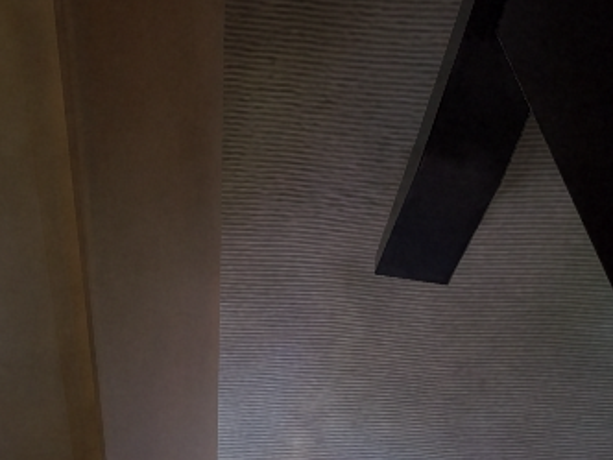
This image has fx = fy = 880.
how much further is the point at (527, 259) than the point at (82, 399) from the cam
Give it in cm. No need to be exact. 88 cm
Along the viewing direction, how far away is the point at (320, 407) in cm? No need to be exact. 105 cm
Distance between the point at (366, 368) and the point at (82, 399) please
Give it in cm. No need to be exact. 98 cm
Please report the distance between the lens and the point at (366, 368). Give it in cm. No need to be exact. 102 cm
